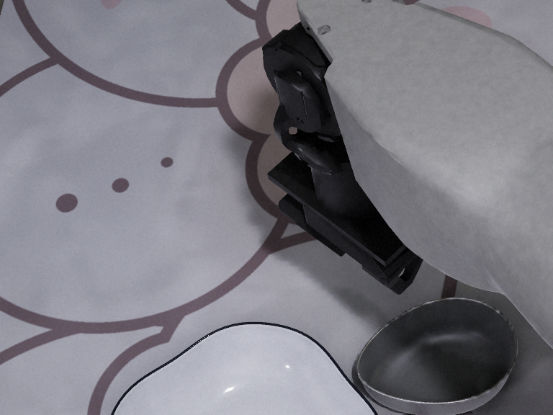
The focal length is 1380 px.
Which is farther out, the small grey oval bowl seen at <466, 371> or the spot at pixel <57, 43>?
The spot at pixel <57, 43>
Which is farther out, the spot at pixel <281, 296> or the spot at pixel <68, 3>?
The spot at pixel <68, 3>
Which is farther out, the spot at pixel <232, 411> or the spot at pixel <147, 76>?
The spot at pixel <147, 76>
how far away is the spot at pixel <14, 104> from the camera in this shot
1198 mm
